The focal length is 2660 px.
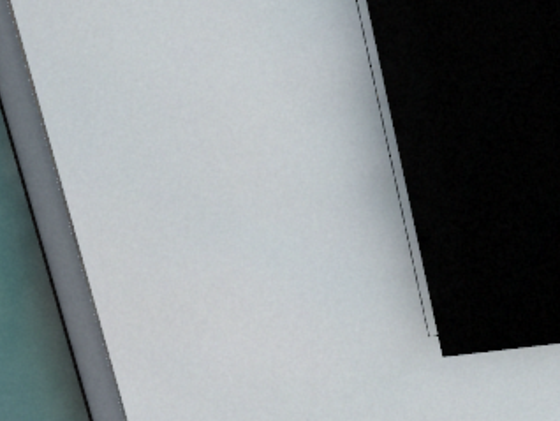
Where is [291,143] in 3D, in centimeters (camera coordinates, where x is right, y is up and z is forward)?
(1.2, 6.9, 275.5)

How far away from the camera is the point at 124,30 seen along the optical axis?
272.3 cm

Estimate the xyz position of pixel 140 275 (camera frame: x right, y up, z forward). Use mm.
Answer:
(-150, -70, 2854)

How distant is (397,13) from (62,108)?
0.410 meters

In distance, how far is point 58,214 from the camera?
9.125 ft

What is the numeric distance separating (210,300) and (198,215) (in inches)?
4.02

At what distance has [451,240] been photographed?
266.5cm

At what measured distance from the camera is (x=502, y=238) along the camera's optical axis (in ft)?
8.715

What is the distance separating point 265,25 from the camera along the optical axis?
106.22 inches

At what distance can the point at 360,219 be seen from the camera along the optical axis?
9.137 feet

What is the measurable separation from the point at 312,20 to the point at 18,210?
35.2cm

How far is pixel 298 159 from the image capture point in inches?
108.77

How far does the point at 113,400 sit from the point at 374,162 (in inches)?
15.73

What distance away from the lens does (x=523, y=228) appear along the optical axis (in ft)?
8.687

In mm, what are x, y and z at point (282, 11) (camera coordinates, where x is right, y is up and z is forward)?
(3, 201, 2688)

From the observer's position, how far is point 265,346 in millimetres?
2872

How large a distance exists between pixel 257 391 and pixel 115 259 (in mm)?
216
